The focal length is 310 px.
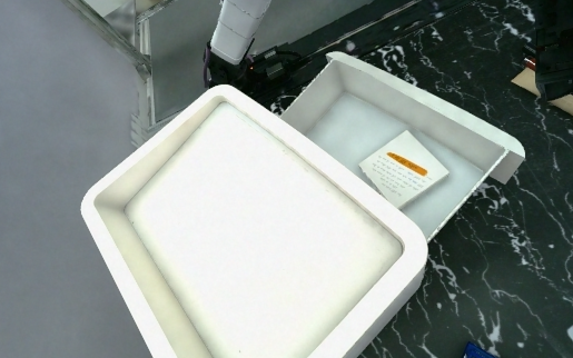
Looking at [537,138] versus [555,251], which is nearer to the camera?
[555,251]

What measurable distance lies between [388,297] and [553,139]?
1.314 ft

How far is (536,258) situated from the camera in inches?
15.07

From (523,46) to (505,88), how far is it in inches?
3.20

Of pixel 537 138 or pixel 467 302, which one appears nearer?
pixel 467 302

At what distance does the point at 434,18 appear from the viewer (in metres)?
0.569

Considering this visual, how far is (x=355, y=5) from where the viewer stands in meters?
0.649

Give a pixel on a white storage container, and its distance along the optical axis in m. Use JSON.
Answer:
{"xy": [288, 302], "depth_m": 0.236}

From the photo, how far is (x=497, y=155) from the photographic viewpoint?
0.318m

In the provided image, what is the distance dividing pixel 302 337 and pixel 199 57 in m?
0.734

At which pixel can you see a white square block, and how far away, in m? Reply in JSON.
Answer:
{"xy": [418, 172], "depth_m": 0.376}

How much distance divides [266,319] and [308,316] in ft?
0.113

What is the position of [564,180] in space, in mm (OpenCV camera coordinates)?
(365, 2, 402)

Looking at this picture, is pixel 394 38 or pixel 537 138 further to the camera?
pixel 394 38

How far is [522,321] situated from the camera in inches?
14.40

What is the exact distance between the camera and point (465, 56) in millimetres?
516

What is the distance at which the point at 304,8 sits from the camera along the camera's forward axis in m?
0.702

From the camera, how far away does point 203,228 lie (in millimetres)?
290

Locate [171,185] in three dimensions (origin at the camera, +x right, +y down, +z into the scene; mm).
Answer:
(-121, 7, 324)
